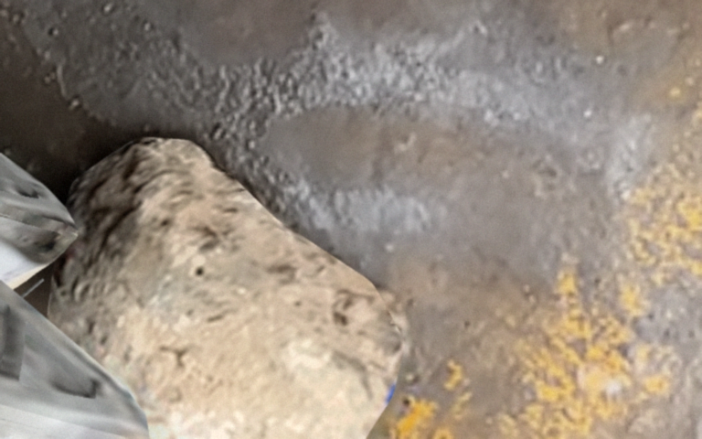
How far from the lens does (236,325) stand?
0.366 metres

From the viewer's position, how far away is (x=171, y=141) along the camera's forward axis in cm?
42.5

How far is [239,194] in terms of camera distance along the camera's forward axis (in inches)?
15.98

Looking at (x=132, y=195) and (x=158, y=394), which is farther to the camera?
(x=132, y=195)

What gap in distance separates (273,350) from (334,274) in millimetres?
48

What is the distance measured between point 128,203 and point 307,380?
0.116 metres

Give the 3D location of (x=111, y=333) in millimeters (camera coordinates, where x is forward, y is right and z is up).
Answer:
(374, -103, -49)

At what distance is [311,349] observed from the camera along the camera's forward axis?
0.369 metres

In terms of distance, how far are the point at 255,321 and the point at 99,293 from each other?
2.81 inches

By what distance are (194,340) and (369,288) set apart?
8.2 centimetres

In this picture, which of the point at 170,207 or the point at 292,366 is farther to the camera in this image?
the point at 170,207

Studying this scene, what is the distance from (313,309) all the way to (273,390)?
0.129ft

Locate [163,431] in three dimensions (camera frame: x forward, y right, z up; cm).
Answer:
(36.6, -7.9, -8.9)

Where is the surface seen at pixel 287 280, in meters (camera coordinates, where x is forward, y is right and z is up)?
(0.382, -0.028, -0.027)

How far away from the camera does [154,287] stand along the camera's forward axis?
1.223 ft

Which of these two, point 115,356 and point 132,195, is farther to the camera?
point 132,195

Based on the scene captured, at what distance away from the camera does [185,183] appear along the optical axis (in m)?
0.405

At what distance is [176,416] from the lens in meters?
0.364

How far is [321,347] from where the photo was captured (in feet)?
1.215

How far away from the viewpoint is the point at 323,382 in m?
0.366
